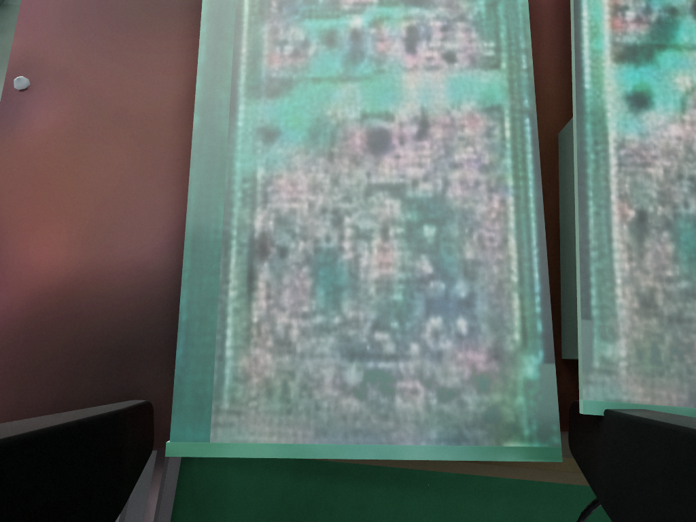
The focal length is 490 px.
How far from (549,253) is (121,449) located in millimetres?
98

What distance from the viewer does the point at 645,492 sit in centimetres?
7.7

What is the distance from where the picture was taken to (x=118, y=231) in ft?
0.39

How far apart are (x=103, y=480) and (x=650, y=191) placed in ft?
0.37

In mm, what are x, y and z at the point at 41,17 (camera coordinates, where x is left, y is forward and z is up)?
(83, 132, 66)

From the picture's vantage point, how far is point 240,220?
96 millimetres

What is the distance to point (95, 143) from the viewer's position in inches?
4.88

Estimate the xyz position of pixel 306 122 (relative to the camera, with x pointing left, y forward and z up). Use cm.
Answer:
(0.8, 10.0, 2.8)

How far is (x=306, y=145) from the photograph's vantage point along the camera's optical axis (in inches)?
3.89

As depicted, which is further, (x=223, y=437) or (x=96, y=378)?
(x=96, y=378)

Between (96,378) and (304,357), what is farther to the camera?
(96,378)

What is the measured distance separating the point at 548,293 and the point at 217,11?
9.0cm

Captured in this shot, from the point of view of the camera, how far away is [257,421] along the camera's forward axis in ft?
0.29

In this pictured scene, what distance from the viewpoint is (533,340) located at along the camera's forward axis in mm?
90

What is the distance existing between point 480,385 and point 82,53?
0.421 ft

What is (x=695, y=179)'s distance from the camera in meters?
0.10
